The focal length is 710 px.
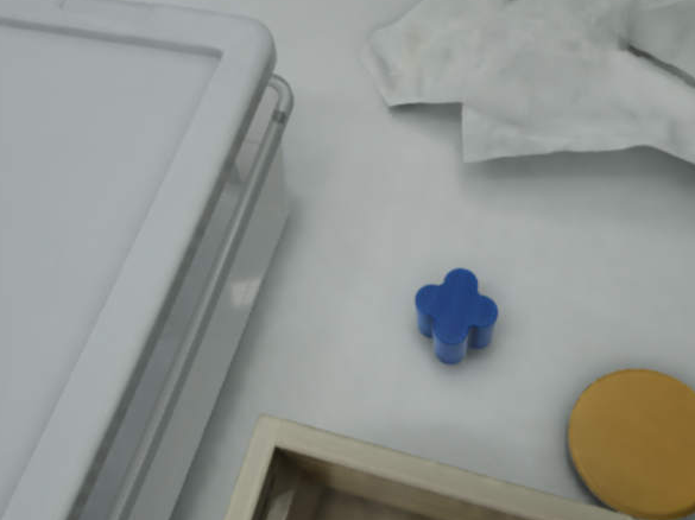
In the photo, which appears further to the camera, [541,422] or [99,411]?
[541,422]

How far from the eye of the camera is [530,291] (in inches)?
16.28

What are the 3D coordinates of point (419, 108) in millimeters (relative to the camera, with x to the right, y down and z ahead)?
(48, -101, 473)

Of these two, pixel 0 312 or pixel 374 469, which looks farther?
pixel 0 312

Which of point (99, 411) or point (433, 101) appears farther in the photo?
point (433, 101)

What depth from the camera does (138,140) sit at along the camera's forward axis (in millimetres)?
336

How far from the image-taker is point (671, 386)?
1.201ft

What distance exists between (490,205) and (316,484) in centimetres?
19.9

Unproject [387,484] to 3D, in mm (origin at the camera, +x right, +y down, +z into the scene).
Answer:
(15, 83, 263)

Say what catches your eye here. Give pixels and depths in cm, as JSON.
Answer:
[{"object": "white tissue", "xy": [549, 76], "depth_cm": 42.8}, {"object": "orange round block", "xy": [661, 473], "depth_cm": 35.1}, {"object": "blue clover block", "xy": [448, 315], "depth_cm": 37.1}]

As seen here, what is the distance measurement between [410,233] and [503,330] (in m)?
0.08

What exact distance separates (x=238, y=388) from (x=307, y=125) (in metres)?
0.18

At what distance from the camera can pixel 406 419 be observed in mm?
392

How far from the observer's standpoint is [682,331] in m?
0.40

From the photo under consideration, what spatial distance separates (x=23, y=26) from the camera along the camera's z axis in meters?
0.38

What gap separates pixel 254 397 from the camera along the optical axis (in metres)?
0.41

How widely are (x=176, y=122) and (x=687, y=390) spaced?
0.29m

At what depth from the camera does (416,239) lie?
0.43m
